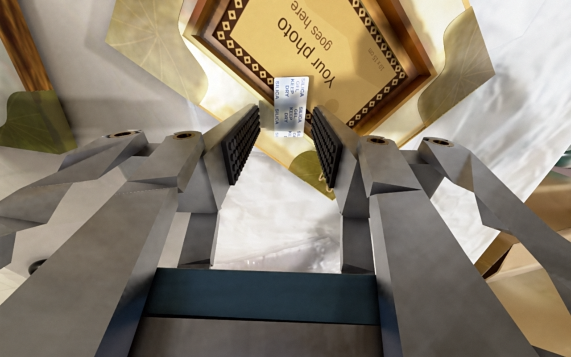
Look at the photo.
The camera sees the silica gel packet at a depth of 13 centimeters.
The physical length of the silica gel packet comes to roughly 4 centimeters.
